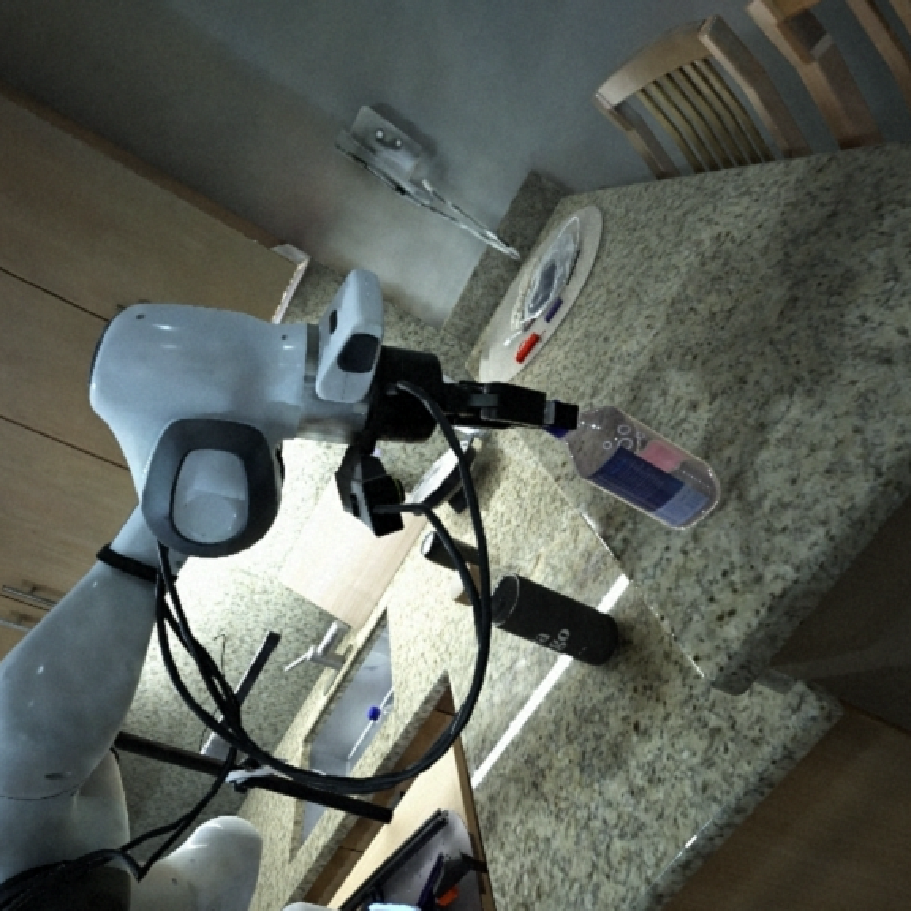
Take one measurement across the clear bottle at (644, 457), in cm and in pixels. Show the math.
True span ≈ 6.8 cm
Endpoints: (619, 499), (659, 434)
Span in the image = √((659 − 619)² + (499 − 434)²) = 76 px
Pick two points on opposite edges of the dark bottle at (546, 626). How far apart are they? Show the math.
True span ≈ 7.0 cm
Endpoints: (539, 645), (559, 593)
Span in the image = √((559 − 539)² + (645 − 593)²) = 56 px
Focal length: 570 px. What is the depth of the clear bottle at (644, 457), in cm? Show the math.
Depth = focal length × true span ÷ span in the image = 570 × 6.8 ÷ 76 = 51.0 cm
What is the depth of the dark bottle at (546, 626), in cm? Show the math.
Depth = focal length × true span ÷ span in the image = 570 × 7.0 ÷ 56 = 71.2 cm
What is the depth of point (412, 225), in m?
1.453
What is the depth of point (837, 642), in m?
0.514
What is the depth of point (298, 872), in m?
1.354
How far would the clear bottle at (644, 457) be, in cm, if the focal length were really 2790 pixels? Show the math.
Depth = focal length × true span ÷ span in the image = 2790 × 6.8 ÷ 76 = 249.6 cm
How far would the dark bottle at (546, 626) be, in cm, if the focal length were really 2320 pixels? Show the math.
Depth = focal length × true span ÷ span in the image = 2320 × 7.0 ÷ 56 = 290.0 cm
